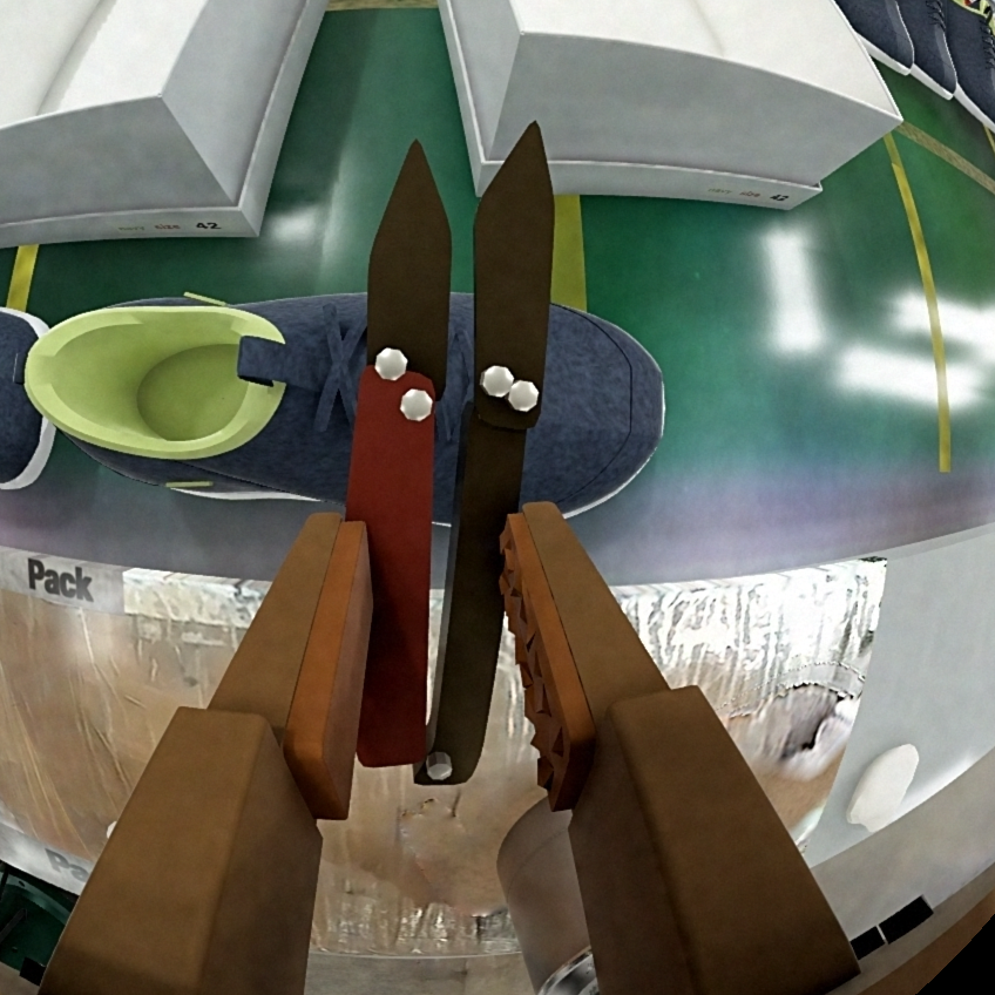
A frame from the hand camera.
The distance from the fingertips to the navy shoe located at (181,366) is 19cm.
